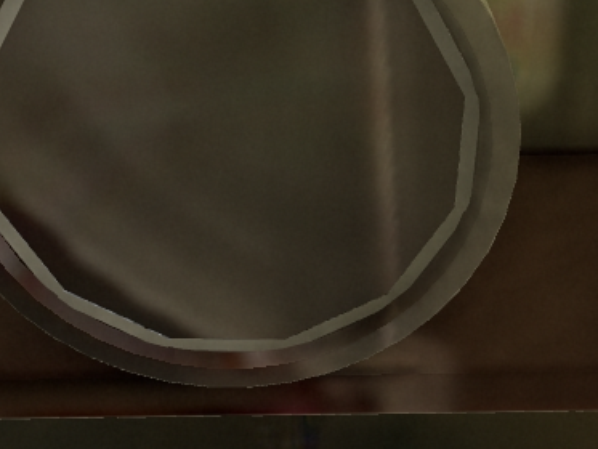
Q: Could you estimate how far the spot at pixel x=153, y=249 is from the camera?
A: 0.109 m
Q: Could you estimate how far the spot at pixel x=80, y=260 is from the camera?
A: 0.109 m
Q: Could you estimate how far the spot at pixel x=5, y=382 is from the camera?
A: 0.121 m
Q: Could you estimate how far the spot at pixel x=61, y=358 is from the camera?
A: 0.124 m
